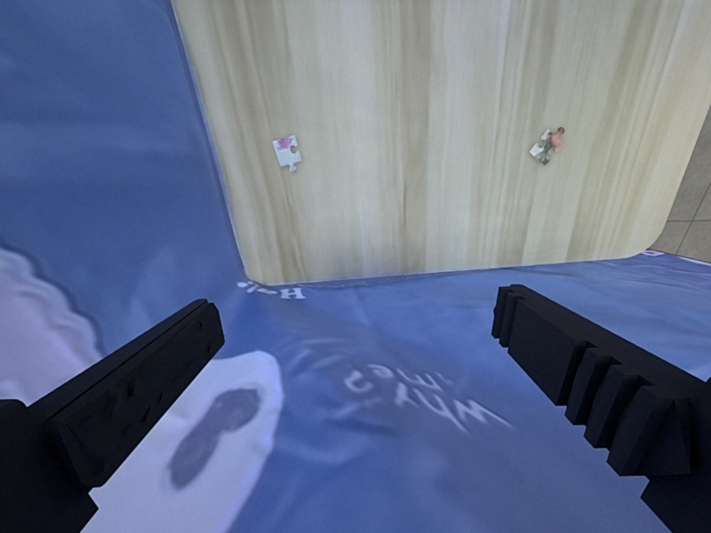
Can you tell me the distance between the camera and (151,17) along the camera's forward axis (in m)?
0.200

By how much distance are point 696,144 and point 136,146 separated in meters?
1.774

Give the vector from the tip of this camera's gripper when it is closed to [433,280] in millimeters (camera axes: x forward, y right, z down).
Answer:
(272, 116, 6)

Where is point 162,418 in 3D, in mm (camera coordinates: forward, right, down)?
(140, -118, 93)

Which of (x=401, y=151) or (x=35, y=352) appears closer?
(x=35, y=352)

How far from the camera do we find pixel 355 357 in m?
0.172

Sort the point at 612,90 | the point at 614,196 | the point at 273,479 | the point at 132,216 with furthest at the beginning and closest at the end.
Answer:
1. the point at 614,196
2. the point at 612,90
3. the point at 132,216
4. the point at 273,479

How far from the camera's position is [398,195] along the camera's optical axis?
305 mm

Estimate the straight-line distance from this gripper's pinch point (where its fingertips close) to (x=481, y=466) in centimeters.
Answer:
9.0

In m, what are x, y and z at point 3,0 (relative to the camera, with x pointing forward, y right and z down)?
(0.123, -0.190, -0.144)

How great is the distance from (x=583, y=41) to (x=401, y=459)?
425 millimetres

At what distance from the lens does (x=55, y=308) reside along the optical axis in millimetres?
123

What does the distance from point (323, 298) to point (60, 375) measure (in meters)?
0.242

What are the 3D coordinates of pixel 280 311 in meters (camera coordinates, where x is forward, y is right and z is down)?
(0.271, -0.089, 0.054)

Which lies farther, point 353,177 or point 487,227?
point 487,227

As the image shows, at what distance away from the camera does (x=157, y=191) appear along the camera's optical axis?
19.2 cm

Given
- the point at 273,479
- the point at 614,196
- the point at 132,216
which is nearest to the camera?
the point at 273,479

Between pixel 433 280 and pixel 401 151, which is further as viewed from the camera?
pixel 433 280

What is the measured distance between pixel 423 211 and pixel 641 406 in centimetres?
30.1

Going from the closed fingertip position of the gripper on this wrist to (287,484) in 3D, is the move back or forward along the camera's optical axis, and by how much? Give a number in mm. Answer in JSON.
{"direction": "forward", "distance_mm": 28}

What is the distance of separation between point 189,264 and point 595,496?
1.013ft

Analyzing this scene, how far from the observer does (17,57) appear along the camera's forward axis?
0.124 meters

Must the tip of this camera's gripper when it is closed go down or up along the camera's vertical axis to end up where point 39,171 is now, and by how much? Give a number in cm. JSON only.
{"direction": "up", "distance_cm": 6.6}

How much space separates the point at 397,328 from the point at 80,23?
0.337 meters

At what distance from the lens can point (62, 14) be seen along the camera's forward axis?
147mm

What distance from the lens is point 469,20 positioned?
0.242 meters

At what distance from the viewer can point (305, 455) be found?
0.105 m
